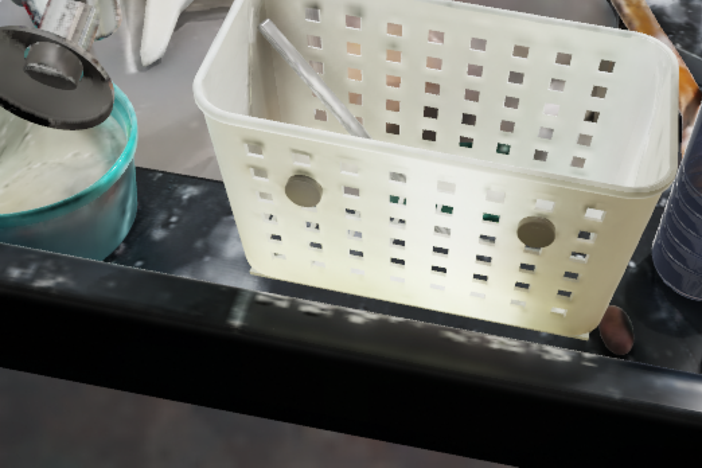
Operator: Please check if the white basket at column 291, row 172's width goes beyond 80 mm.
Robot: Yep.
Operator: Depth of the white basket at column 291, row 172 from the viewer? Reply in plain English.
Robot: From where the picture was taken, the white basket at column 291, row 172 is about 357 mm away.
